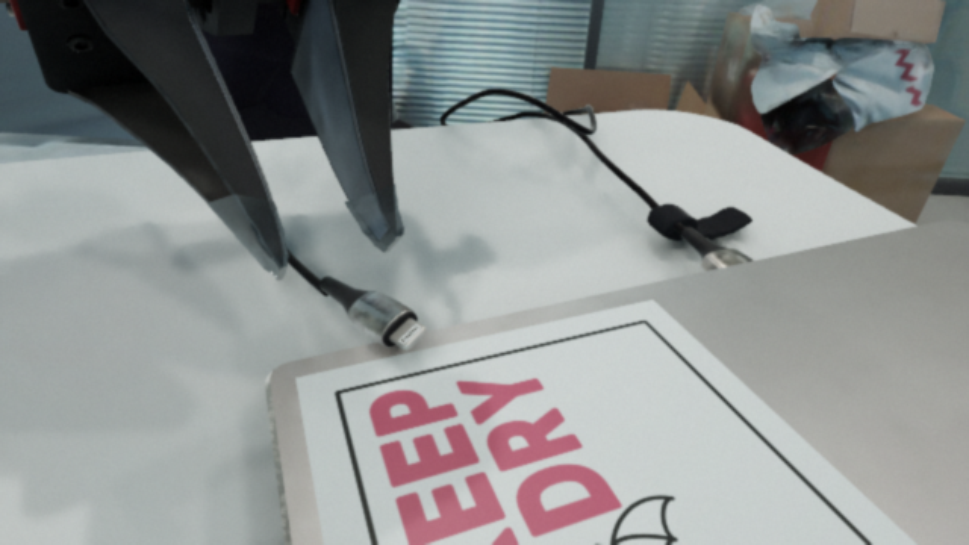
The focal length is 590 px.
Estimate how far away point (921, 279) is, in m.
0.167
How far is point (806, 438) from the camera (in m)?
0.115
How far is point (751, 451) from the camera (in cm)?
11.2
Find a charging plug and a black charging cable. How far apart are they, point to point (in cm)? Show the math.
Charging plug: pixel (388, 327), depth ≈ 13.1 cm
Black charging cable: pixel (732, 223), depth ≈ 22.9 cm
Gap across the image ≈ 12.1 cm
Depth gap = 22.9 - 13.1 = 9.8 cm
Distance = √(gap across the image² + depth gap²) = √(12.1² + 9.8²) = 15.6 cm
